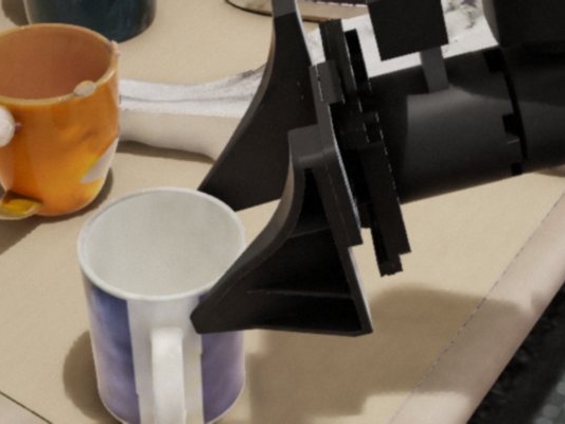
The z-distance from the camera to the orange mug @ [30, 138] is 24 inches.
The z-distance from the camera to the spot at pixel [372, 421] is 22 inches.
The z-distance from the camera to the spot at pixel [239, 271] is 18 inches.
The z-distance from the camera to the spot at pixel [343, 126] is 17 inches.
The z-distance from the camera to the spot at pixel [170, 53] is 32 inches.
